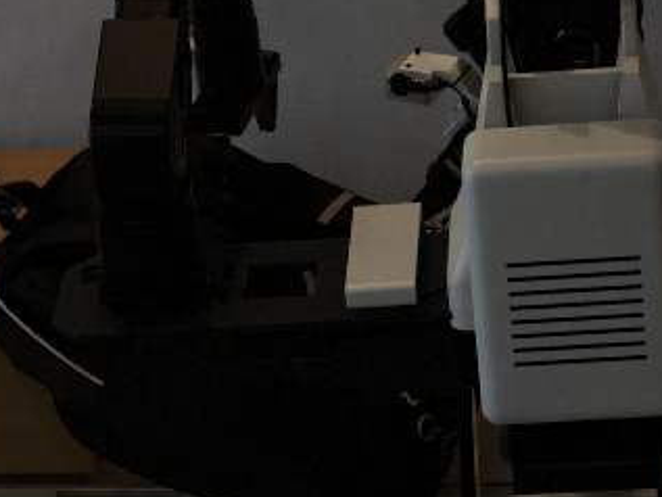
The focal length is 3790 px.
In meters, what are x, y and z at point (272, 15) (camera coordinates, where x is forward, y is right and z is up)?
(3.609, -0.056, 0.221)

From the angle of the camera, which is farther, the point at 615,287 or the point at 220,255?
the point at 220,255

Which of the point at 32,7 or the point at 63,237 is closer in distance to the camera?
the point at 63,237

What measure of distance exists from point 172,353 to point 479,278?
0.283 metres

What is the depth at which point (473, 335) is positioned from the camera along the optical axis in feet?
11.227

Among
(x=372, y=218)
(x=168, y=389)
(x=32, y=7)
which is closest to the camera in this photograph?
(x=372, y=218)

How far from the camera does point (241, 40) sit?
130.38 inches

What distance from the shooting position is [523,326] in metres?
2.860

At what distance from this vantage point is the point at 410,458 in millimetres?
3242

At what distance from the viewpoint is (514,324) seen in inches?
112.56

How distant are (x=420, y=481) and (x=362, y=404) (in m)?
0.083

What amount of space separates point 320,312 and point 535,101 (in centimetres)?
23.7

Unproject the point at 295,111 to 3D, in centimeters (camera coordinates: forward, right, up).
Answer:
(365.9, -3.4, 13.2)

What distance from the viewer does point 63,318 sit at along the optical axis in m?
2.986

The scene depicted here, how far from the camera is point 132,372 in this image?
3.315 m

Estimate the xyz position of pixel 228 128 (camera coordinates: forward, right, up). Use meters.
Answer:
(3.333, -0.090, 0.106)

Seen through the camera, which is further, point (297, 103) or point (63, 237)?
point (297, 103)

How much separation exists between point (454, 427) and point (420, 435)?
0.054m

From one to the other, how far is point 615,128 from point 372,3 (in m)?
0.786

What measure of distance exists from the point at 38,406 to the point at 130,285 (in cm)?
48.1

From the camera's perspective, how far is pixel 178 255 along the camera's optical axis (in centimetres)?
296.7

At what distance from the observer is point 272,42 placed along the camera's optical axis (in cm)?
362.3

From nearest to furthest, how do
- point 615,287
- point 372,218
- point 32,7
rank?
1. point 615,287
2. point 372,218
3. point 32,7
